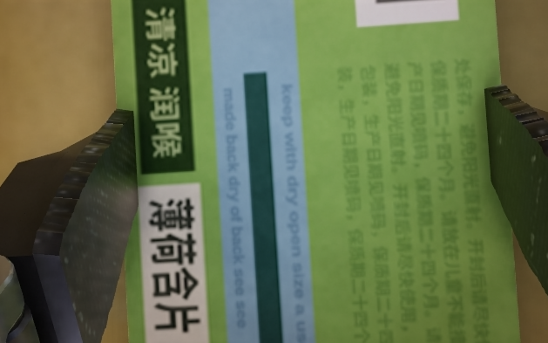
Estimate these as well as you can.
### Along the viewing direction, how far away is point (355, 278), in centimetres? Format: JSON
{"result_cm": 11.9}

### Please tell me the depth of point (274, 103) as seen from the camera. (Unit: centimetres) Format: JSON
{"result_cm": 12.0}

### What's the distance from my viewpoint to point (245, 107), in centimetres? Format: JSON
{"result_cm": 12.1}

### Point (315, 7) is how far from the camera, in centimetres? Format: JSON
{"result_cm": 12.1}

### At what distance from the camera does point (348, 5) appear, in centimetres? Format: JSON
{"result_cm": 12.1}

### what depth is point (217, 148) at
(Unit: centimetres) Format: JSON
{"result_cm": 12.1}

### what is distance of point (372, 288) to the camera
(Unit: centimetres) Format: JSON
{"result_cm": 11.9}

